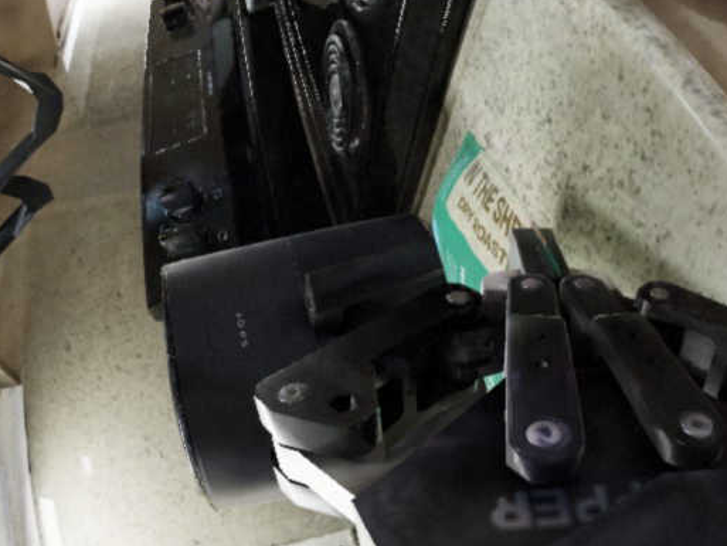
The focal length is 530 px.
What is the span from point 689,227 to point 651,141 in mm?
51

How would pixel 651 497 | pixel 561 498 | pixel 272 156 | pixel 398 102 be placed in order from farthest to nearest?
1. pixel 272 156
2. pixel 398 102
3. pixel 561 498
4. pixel 651 497

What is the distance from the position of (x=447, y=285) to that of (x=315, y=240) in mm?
418

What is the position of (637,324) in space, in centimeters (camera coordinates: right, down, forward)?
(5.5, 1.1, 9.8)

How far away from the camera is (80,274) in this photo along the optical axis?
0.789 m

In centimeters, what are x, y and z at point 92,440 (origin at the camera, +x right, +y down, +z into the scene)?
(-38.6, 23.5, 66.3)

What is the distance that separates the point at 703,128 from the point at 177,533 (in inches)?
27.91

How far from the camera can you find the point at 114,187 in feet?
2.894

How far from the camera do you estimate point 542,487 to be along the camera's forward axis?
72mm

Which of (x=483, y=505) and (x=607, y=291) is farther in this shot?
(x=607, y=291)

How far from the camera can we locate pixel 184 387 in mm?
437

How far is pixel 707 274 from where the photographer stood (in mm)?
222

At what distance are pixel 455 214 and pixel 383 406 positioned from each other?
0.523 ft

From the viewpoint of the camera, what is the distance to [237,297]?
1.592ft

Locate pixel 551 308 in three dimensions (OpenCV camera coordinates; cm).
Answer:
(4.2, 0.8, 11.4)

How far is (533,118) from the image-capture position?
0.345 m

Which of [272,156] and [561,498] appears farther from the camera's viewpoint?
[272,156]

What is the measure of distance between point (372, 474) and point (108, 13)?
1.434 metres

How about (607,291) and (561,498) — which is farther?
(607,291)

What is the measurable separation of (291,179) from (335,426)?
0.711m

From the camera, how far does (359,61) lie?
21.41 inches

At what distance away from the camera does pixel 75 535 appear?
1.941ft

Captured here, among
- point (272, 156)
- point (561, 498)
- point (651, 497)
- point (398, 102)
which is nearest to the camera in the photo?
point (651, 497)
